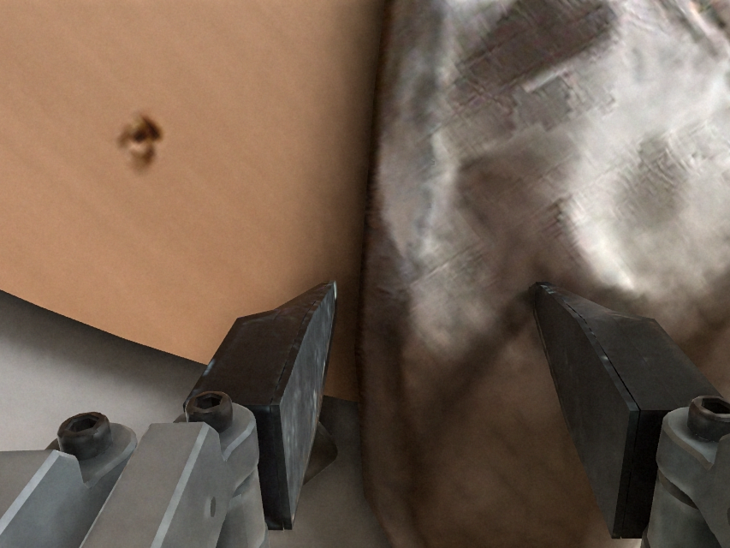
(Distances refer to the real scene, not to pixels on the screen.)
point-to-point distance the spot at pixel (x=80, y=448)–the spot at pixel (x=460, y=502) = 9.5 cm.
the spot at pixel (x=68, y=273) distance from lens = 13.1 cm.
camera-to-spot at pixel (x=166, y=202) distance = 13.2 cm.
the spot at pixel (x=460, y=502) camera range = 13.7 cm.
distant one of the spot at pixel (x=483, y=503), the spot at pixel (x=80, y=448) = The spot at pixel (x=483, y=503).
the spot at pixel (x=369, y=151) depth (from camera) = 13.9 cm.
